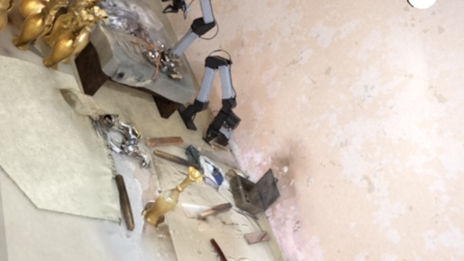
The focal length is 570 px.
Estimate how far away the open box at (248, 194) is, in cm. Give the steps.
Actual size ≈ 23.5 cm
Opposite edges: (233, 198), (277, 187)
Size in pixels = √((277 − 233)² + (198 − 187)²) = 45 px
Distance from the camera = focal length × actual size ÷ size in pixels = 570 × 23.5 ÷ 45 = 297.7 cm
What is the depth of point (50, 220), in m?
2.005
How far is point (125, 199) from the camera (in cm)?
230.6
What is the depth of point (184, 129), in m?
3.137
